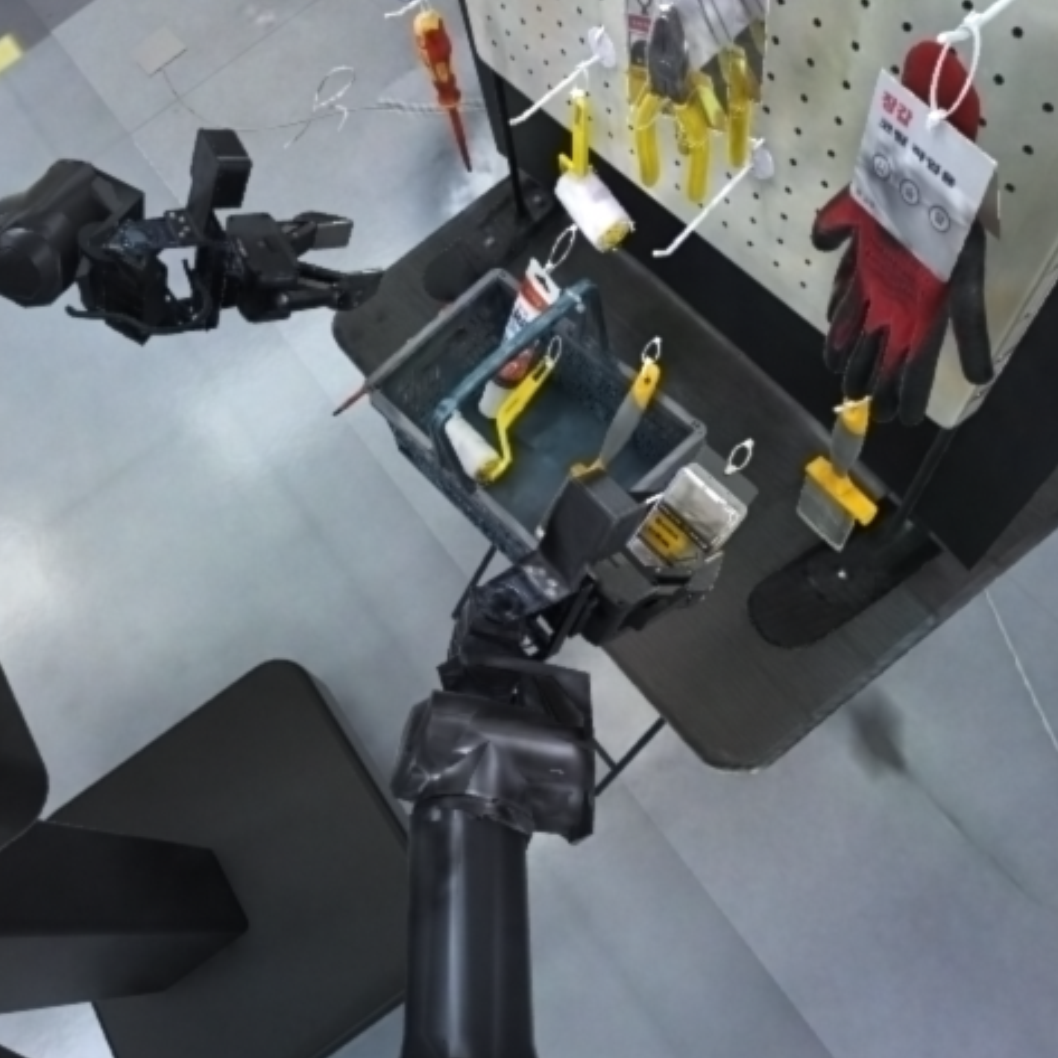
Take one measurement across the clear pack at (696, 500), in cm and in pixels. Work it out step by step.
Real size ≈ 6.2 cm
Opposite edges: (671, 481), (734, 529)
Size in pixels = √((734 − 671)² + (529 − 481)²) = 79 px
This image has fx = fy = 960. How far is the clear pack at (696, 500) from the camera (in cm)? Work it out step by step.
Distance from the camera = focal length × real size / size in pixels = 960 × 6.2 / 79 = 75.3 cm
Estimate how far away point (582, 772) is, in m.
0.597
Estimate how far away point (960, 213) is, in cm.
44.2
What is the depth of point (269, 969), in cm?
146.2
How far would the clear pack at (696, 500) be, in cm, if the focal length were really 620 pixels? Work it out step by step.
Distance from the camera = focal length × real size / size in pixels = 620 × 6.2 / 79 = 48.7 cm
